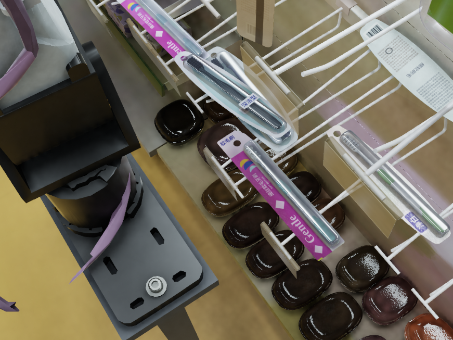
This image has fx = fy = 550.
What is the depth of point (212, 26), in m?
1.405
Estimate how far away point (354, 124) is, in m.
1.112
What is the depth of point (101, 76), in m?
0.321
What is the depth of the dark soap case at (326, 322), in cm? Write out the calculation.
True size ~ 14.9 cm
Edges: (304, 337), (357, 302)
Size in pixels = sqrt((357 - 304)**2 + (337 - 302)**2) = 64 px
Depth = focal length * true size / size in pixels = 550 * 14.9 / 64 = 128.0 cm
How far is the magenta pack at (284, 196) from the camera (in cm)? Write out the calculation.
True size ~ 22.8 cm
Edges: (230, 133), (332, 251)
Size in pixels = sqrt((332 - 230)**2 + (251 - 133)**2) = 156 px
Depth = focal length * true size / size in pixels = 550 * 22.8 / 156 = 80.4 cm
